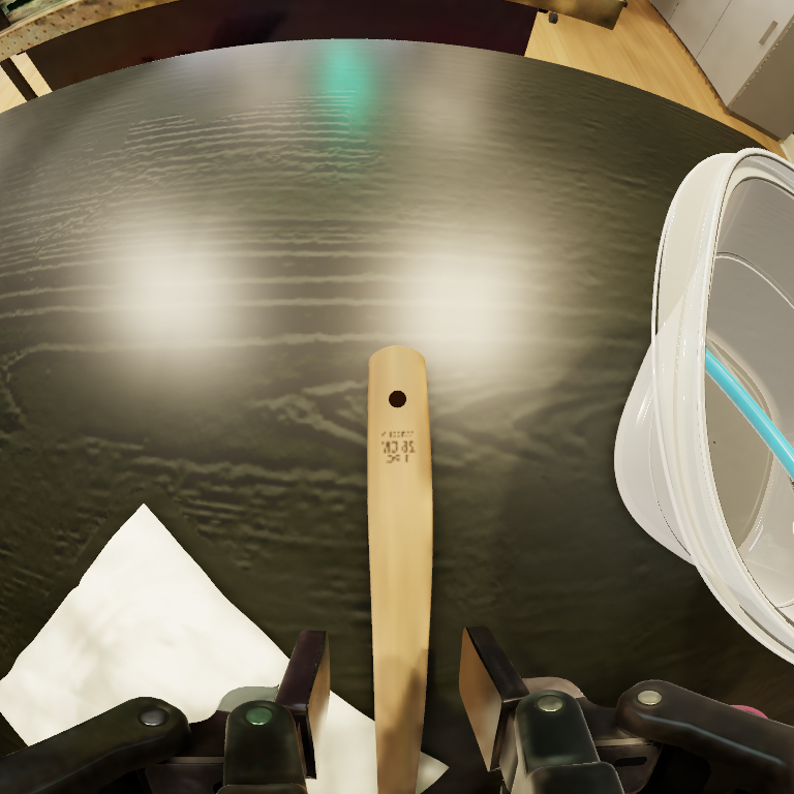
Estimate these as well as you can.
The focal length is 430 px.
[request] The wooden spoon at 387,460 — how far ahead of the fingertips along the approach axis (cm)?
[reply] about 4.0 cm
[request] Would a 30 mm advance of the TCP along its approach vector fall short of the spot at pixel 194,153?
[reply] yes
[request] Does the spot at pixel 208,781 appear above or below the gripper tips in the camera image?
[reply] below
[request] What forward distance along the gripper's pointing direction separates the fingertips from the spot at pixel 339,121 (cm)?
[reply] about 6.9 cm
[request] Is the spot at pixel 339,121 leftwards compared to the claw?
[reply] yes
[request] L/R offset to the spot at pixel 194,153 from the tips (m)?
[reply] 0.098 m left
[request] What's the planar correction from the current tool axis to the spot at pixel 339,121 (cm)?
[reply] 2.2 cm left, then 21.9 cm up
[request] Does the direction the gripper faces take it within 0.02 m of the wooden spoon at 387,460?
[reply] no
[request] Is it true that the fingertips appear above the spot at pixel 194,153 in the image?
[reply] no
